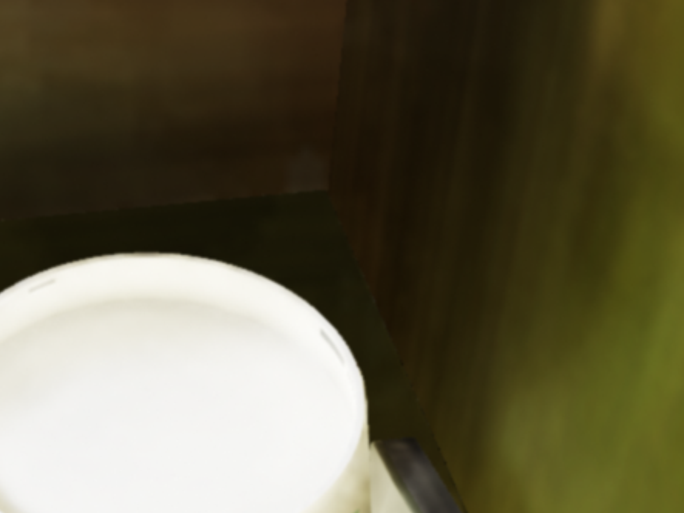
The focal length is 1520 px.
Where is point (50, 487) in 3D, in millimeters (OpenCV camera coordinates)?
(-39, 31, 199)

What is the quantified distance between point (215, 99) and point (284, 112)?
0.81 inches

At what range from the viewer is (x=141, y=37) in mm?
391

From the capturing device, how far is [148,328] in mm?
226

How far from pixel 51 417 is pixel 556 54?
0.116 m

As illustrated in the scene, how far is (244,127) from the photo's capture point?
417 millimetres

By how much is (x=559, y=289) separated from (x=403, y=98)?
0.093m

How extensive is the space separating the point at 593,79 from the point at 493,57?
46mm

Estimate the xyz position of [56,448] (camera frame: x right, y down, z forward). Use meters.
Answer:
(-0.039, 0.026, 0.205)

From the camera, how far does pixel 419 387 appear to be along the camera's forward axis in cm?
36.9

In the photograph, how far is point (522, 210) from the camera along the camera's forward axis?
295 mm

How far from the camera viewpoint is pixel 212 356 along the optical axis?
0.223m

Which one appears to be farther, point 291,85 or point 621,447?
point 291,85

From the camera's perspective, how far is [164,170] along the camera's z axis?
1.374ft

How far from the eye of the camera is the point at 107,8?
0.384 metres

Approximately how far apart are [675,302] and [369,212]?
0.165 meters

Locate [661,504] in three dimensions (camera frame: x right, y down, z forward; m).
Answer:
(0.052, 0.040, 0.249)

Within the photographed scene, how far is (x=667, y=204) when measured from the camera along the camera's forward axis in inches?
9.38

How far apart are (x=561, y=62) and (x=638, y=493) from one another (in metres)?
0.076
